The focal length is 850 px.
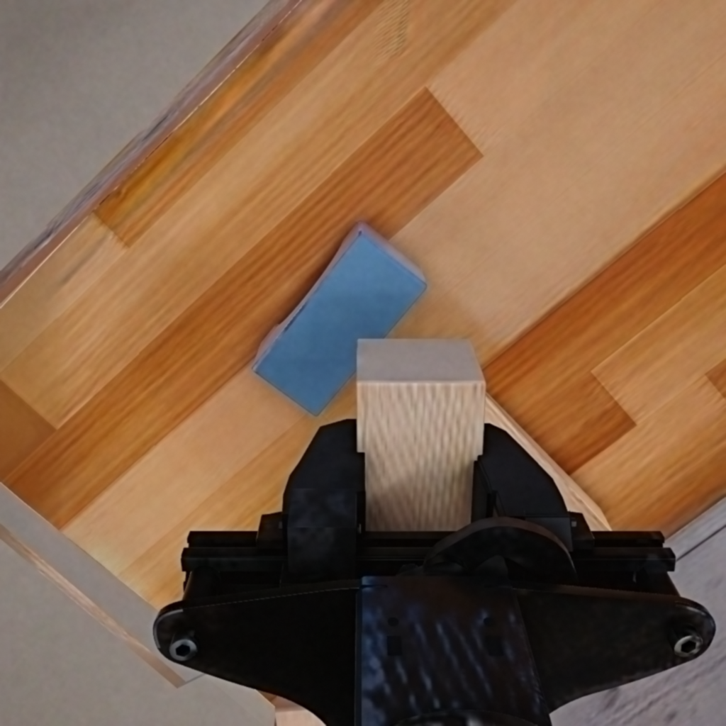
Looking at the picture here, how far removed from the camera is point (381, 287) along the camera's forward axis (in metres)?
0.28

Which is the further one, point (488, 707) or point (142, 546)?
point (142, 546)

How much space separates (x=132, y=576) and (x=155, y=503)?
0.04 m

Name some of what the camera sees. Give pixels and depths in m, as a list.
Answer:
- blue arch (308, 334): 0.288 m

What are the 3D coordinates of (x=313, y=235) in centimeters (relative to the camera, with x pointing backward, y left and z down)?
(-30.7, 1.8, -4.6)

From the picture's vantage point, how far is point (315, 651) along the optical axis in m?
0.16

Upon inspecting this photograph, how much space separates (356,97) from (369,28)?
0.88 inches

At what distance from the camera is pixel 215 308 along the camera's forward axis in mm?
316

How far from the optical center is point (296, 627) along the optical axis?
15.4 centimetres

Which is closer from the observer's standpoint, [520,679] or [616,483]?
[520,679]

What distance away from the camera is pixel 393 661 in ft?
0.43

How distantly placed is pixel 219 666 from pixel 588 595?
0.225 feet

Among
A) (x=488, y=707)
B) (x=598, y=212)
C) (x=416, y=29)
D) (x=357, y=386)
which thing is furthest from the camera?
(x=598, y=212)

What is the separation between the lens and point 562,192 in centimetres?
30.3

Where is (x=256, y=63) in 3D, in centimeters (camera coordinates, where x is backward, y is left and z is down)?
(-28.8, 3.6, -10.1)

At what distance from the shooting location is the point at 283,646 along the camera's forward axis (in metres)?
0.16

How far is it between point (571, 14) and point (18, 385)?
0.24 m

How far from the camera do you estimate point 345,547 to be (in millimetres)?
164
